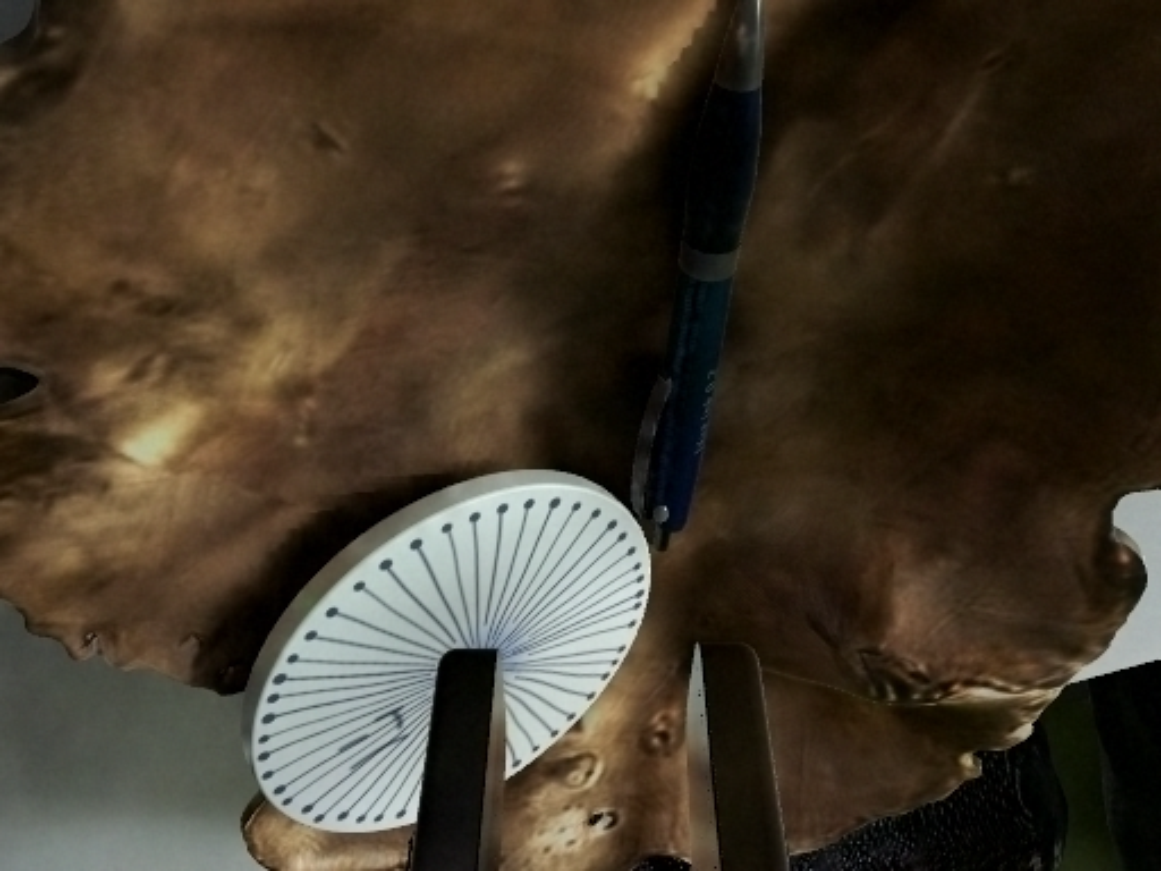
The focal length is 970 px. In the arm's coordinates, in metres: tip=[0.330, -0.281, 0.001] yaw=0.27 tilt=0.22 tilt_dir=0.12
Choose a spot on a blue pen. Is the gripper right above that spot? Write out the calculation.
Blue pen: at (722, 207)
Where the gripper would land: (487, 261)
Gap right in the image ≈ 0.039 m
Gap up in the image ≈ 0.014 m
Image right, in the arm's axes = (cos(yaw), sin(yaw)) = (cos(0.27), sin(0.27)) = (0.964, 0.267)
Image up, in the arm's axes = (-sin(yaw), cos(yaw)) = (-0.267, 0.964)
Move = gap right × image right + gap up × image up = 0.039 × (0.964, 0.267) + 0.014 × (-0.267, 0.964) = (0.034, 0.024) m
Target = tip + move = (0.330, -0.281) + (0.034, 0.024) = (0.364, -0.257) m
Length of the move = √(0.034² + 0.024²) = 0.042 m
Lined up (within 0.02 m)? 0.042 ≥ 0.02, so no
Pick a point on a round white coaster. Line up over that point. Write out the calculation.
Round white coaster: at (586, 581)
Where the gripper would land: (487, 261)
Gap right in the image ≈ 0.016 m
Gap up in the image ≈ -0.085 m
Image right, in the arm's axes = (cos(yaw), sin(yaw)) = (cos(0.27), sin(0.27)) = (0.964, 0.267)
Image up, in the arm's axes = (-sin(yaw), cos(yaw)) = (-0.267, 0.964)
Move = gap right × image right + gap up × image up = 0.016 × (0.964, 0.267) + (-0.085) × (-0.267, 0.964) = (0.038, -0.078) m
Target = tip + move = (0.330, -0.281) + (0.038, -0.078) = (0.368, -0.359) m
Length of the move = √(0.038² + (-0.078)²) = 0.087 m
Lined up to begin with (within 0.02 m)? 0.087 ≥ 0.02, so no
